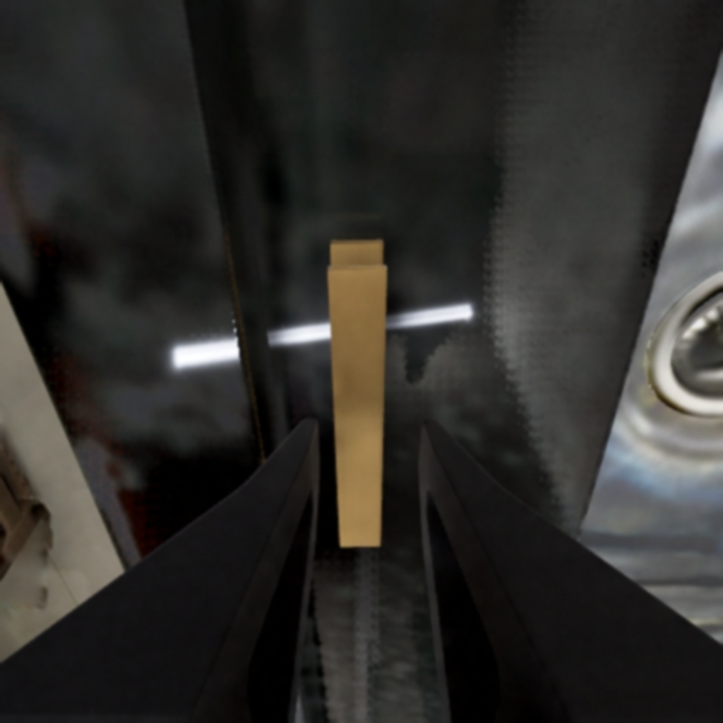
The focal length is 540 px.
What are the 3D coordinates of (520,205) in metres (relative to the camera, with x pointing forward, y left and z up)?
(0.104, -0.031, 0.030)

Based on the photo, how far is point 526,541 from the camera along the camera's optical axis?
65mm

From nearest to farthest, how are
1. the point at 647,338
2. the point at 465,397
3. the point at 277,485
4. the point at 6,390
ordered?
the point at 277,485 < the point at 465,397 < the point at 647,338 < the point at 6,390

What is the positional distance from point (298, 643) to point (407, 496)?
0.202 feet

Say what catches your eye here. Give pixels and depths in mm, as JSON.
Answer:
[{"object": "clothespin", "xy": [360, 298], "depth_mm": 98}]

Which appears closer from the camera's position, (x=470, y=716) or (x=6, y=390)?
(x=470, y=716)

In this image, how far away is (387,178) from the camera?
0.102 m

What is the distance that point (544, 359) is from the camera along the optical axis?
0.124 m

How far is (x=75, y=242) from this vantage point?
88 mm

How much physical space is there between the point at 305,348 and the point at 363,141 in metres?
0.046

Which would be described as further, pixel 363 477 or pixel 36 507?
pixel 36 507

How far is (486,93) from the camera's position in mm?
94

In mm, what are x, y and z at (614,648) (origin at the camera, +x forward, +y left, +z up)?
(47, -22, -25)

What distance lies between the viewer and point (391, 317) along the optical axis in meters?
0.118

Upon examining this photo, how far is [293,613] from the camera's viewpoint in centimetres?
9.4

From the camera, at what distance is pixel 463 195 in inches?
4.07

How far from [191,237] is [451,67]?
53 mm

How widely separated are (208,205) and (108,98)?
0.019 metres
